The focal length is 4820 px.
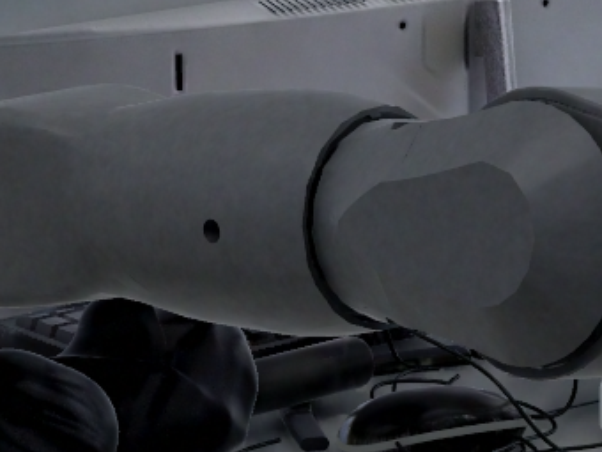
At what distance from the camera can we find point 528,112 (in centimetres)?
192.1

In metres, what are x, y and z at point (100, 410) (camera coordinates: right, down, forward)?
(-0.104, 0.095, 2.489)

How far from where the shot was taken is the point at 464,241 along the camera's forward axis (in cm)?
192.0

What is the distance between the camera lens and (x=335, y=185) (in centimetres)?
199.6

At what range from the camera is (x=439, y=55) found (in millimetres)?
2708

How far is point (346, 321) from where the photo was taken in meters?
2.027

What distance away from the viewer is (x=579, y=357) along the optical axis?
75.47 inches

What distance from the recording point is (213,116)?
2.064 m

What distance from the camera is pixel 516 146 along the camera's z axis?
1.910 m

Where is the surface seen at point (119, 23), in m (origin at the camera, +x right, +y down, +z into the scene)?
(-0.098, -0.109, 2.617)

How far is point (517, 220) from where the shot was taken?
1.899m

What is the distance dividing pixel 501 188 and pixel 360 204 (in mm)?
80

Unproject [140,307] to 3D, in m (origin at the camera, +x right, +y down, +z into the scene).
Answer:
(-0.085, 0.043, 2.552)
